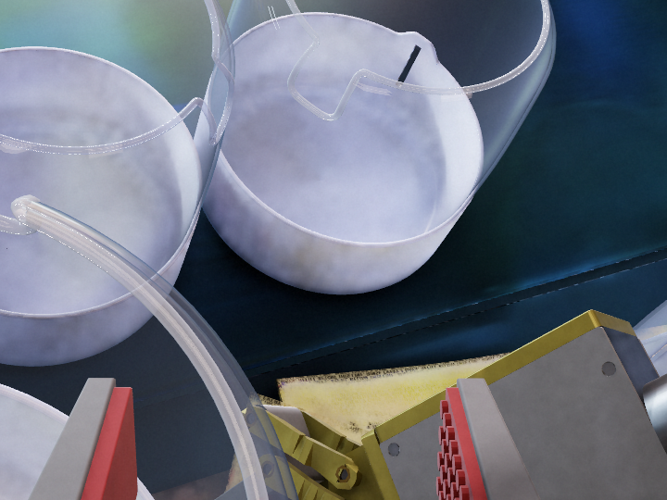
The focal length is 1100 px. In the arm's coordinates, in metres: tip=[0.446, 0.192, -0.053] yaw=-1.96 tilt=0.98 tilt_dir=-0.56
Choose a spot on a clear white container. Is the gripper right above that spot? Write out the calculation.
Clear white container: pixel (306, 181)
Spot straight below the gripper: (271, 458)
Gap right in the picture ~ 0.078 m
Gap up in the picture ~ 0.255 m
Picture right, in the arm's axes = (cos(yaw), sin(yaw)) = (cos(-1.96), sin(-1.96)) = (-0.379, -0.925)
Picture up, in the arm's axes = (-sin(yaw), cos(yaw)) = (0.925, -0.379)
Move = gap right * picture right + gap up * picture up = 0.078 * (-0.379, -0.925) + 0.255 * (0.925, -0.379) = (0.206, -0.169) m
Goal = tip + move = (0.446, 0.192) + (0.206, -0.169) = (0.652, 0.023) m
Distance to move = sqrt(0.206**2 + (-0.169)**2) = 0.266 m
Lined up (within 0.02 m)? 0.266 >= 0.02, so no
